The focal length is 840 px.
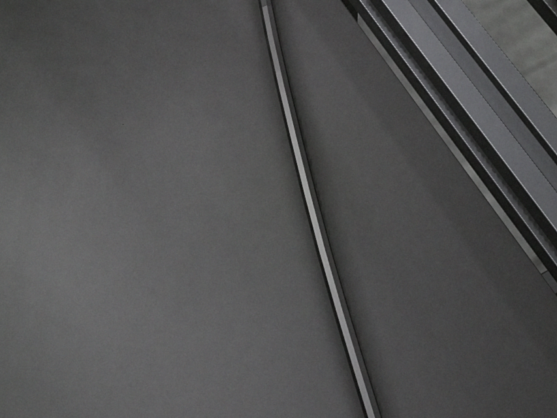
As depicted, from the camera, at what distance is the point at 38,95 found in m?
0.380

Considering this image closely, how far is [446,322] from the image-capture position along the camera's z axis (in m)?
0.328

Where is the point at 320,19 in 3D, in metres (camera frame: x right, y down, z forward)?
(0.020, -0.088, 0.388)

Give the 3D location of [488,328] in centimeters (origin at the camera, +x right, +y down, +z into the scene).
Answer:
(8.2, 4.7, 32.6)

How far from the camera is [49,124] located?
0.374 metres

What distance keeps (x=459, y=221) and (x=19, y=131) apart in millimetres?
196

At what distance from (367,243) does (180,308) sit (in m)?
0.080

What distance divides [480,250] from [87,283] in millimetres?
160

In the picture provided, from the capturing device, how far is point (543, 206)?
319 mm

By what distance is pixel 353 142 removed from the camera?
0.362 m

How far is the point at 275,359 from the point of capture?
32.6cm

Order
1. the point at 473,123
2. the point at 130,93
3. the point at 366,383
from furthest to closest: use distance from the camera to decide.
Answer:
the point at 130,93, the point at 473,123, the point at 366,383

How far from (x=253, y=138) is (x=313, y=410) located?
12.0 centimetres

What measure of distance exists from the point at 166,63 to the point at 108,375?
0.144m

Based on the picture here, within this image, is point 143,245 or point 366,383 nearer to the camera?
point 366,383

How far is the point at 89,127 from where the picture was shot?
14.65 inches

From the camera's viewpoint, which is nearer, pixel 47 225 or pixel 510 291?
pixel 510 291

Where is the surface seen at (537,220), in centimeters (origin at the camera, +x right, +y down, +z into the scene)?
(10.1, 0.4, 32.5)

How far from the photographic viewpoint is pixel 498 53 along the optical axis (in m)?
0.347

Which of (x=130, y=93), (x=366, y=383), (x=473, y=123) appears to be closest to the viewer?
(x=366, y=383)

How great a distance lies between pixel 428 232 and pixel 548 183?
0.169 ft

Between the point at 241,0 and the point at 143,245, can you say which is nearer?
the point at 143,245

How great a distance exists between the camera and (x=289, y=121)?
0.360 metres
